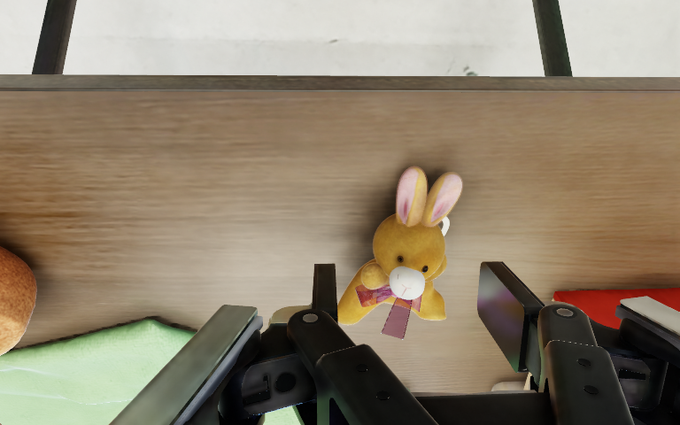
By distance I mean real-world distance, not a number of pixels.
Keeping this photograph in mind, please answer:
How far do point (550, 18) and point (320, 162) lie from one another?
1.858ft

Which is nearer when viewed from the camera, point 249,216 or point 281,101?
point 281,101

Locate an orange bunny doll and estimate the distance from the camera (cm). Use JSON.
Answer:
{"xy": [410, 281], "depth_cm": 20.2}

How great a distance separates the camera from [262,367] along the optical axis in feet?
0.361

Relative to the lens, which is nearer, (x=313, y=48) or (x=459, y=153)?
(x=459, y=153)

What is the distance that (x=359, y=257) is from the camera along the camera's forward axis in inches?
9.54

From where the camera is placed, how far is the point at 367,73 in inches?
35.31

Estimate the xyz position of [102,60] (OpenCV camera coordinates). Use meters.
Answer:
(-0.454, -0.290, 0.871)

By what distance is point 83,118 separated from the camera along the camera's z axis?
189 mm

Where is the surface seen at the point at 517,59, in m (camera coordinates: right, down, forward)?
(0.346, -0.297, 0.887)

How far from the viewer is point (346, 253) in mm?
241

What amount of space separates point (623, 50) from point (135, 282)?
0.978m

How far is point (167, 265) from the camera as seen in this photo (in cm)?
24.2

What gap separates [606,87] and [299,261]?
163 millimetres

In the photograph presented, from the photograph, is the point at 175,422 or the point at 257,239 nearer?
the point at 175,422

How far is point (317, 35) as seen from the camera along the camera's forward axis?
0.851m

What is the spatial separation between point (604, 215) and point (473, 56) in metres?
0.729

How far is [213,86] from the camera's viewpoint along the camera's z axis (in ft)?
0.607
